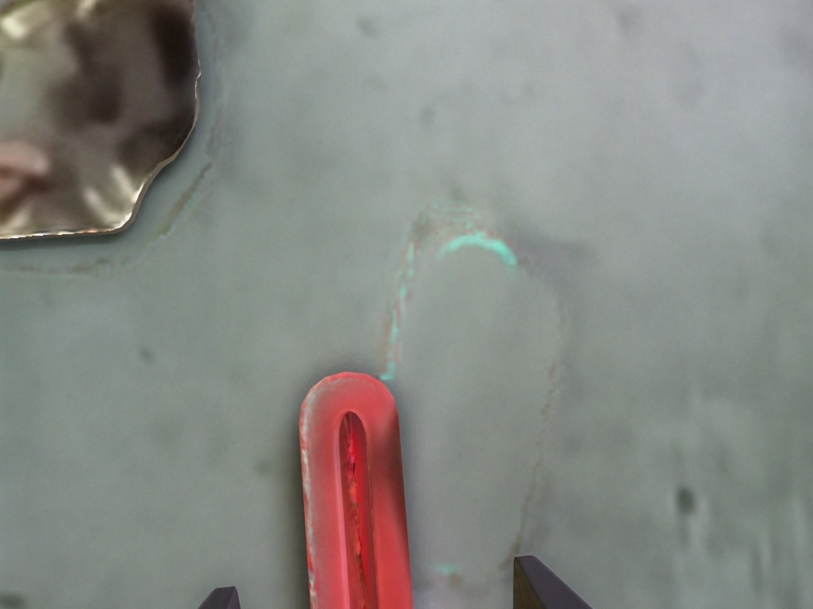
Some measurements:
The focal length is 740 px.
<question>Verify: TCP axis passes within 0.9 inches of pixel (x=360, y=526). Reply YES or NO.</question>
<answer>YES</answer>
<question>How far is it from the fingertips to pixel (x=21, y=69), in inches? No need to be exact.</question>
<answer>approx. 5 inches</answer>
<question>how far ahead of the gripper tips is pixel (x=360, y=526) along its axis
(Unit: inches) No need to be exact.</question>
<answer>approx. 1 inch</answer>
